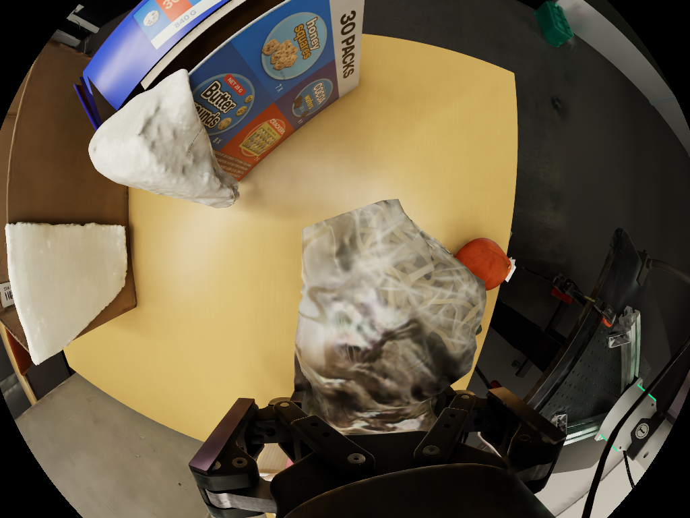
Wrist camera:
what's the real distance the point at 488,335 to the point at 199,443 137.5 centimeters
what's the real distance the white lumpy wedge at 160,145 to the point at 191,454 69.7 centimeters
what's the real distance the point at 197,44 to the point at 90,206 30.7 centimeters
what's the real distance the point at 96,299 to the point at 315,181 41.7 centimeters
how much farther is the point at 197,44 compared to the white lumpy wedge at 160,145 7.3 centimeters
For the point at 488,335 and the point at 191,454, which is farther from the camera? the point at 488,335
